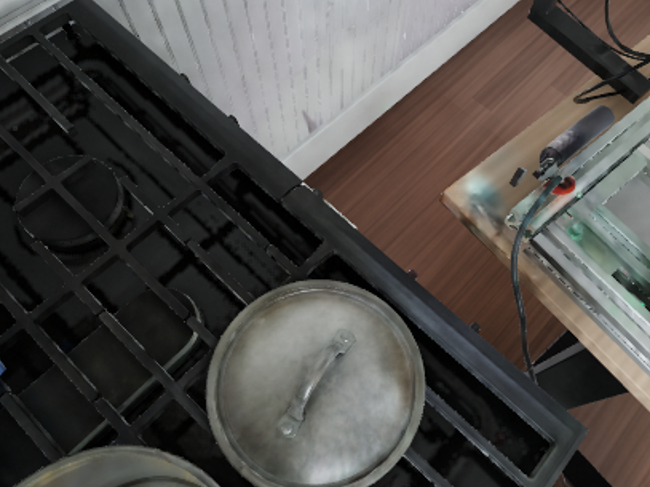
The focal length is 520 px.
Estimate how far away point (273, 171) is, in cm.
56.2
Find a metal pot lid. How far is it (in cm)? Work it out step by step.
Position in the image: (323, 407)
Endpoints: (206, 390), (424, 390)
Size in the image = 424 - 206 = 218 px
Real size ≈ 19.3 cm
Depth = focal length · real size / size in the image = 520 · 19.3 / 218 = 46.0 cm
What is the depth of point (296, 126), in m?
1.426
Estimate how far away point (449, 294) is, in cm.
152.5
